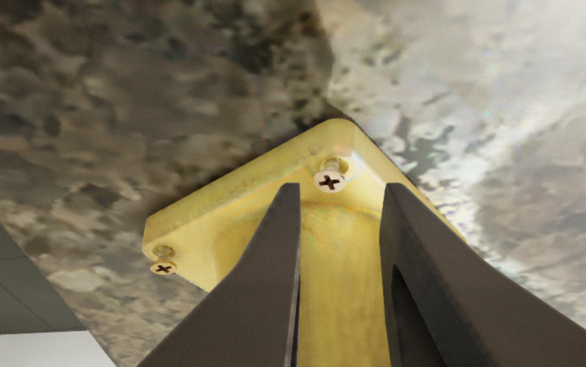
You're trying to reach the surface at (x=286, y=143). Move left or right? Left
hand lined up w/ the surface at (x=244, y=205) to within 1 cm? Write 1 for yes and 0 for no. 0
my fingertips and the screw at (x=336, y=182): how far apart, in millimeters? 8 mm
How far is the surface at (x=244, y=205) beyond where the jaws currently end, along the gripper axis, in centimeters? 1.5 cm
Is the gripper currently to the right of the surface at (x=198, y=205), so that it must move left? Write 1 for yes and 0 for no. 1
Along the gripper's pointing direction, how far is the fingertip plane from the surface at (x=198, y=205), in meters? 0.019 m
